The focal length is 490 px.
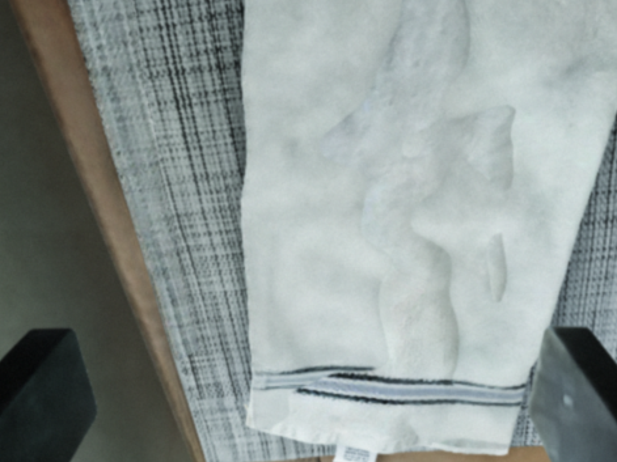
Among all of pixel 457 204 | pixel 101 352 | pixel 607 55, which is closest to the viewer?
pixel 607 55

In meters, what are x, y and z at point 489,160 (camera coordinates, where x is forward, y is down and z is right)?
(0.215, -0.031, 0.080)

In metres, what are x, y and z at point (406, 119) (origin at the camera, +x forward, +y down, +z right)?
(0.206, -0.047, 0.042)

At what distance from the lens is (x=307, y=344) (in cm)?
25.6

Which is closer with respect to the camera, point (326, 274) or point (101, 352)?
point (326, 274)

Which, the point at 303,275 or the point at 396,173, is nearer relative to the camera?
the point at 396,173

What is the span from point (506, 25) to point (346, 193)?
0.091 m

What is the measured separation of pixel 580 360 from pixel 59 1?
0.230 m

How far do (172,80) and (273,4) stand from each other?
0.182 ft

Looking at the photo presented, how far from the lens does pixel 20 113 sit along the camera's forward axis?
0.328 meters

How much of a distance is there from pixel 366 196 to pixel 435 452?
0.175 m

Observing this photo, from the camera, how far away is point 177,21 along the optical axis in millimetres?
209

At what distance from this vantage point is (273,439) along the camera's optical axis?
0.294m

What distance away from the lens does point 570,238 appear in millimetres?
214

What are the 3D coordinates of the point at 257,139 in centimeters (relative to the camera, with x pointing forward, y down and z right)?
(21.2, -3.9, -2.2)

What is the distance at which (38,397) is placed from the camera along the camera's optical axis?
0.078 m

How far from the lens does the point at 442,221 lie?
222mm

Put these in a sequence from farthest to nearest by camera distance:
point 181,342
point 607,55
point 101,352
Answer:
point 101,352 → point 181,342 → point 607,55

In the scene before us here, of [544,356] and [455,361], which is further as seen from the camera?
[455,361]

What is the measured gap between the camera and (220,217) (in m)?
0.241

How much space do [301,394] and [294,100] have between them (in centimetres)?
15.9

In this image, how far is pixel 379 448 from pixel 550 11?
23.6 centimetres

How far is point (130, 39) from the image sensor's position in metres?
0.212
